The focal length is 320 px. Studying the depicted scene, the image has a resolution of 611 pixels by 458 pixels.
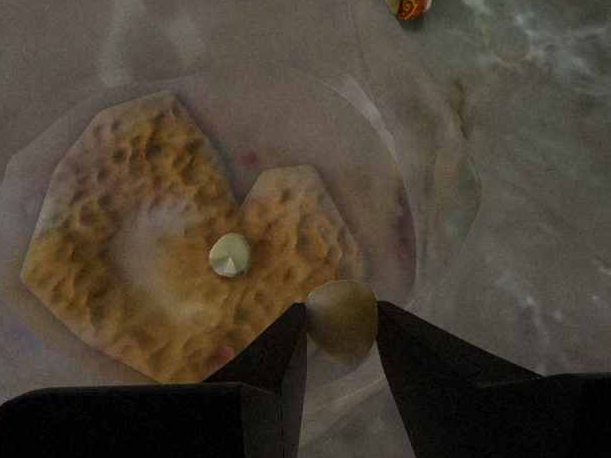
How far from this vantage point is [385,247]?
0.181m

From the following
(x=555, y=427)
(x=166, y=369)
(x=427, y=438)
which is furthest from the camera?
(x=166, y=369)

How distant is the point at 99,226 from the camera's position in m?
0.178

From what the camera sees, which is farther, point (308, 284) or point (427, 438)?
point (308, 284)

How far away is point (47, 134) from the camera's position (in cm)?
19.5

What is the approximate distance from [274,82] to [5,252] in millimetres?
183

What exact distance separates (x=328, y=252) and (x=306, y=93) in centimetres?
10.2

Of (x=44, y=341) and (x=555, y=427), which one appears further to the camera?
(x=44, y=341)

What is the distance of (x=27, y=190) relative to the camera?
188 millimetres

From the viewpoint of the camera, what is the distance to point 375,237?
0.598 ft

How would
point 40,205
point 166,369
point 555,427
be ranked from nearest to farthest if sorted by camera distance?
point 555,427 → point 166,369 → point 40,205

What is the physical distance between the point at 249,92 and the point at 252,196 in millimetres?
70

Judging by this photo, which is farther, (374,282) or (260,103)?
(260,103)

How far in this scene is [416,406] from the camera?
0.076 m

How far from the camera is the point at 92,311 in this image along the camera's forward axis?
0.167 m

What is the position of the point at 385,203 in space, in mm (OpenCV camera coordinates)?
(47, -15, 186)

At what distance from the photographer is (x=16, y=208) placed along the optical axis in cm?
18.6

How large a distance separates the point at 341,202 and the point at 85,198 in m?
0.143

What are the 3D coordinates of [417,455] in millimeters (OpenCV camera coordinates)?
(27, 54, 77)

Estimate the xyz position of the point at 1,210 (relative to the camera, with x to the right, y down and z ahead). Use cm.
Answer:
(-17.4, -1.1, 18.6)

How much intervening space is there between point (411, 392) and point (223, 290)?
0.114 m

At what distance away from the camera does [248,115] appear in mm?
198

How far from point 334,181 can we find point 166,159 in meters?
0.097
